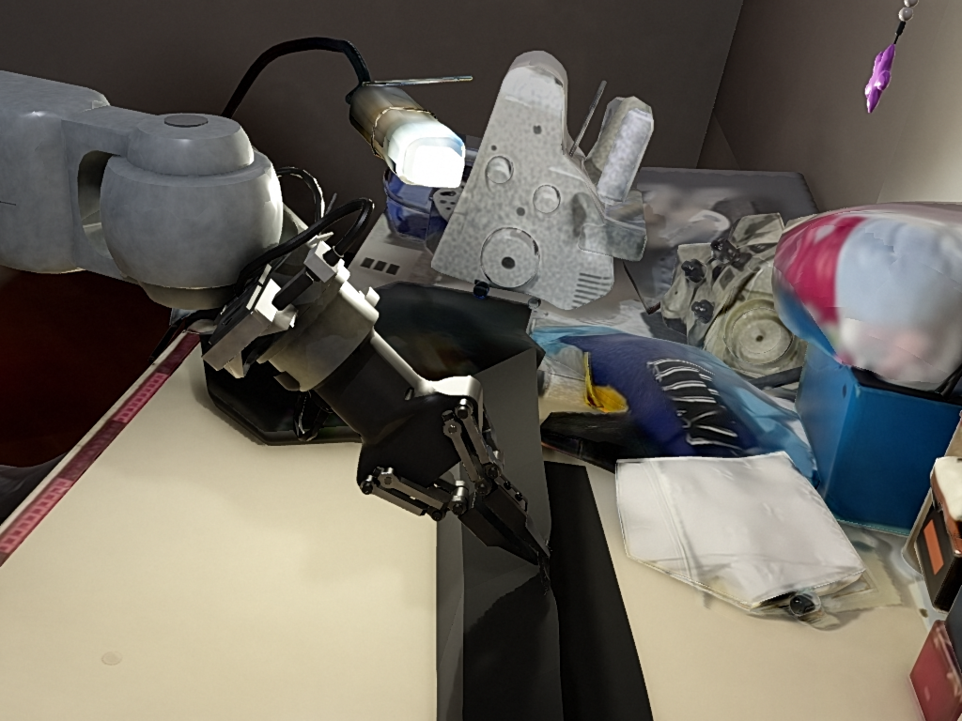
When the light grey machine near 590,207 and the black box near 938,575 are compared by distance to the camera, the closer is the black box.
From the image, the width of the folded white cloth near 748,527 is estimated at 18.7 cm.
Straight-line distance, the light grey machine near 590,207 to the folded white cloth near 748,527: 48.6 cm.
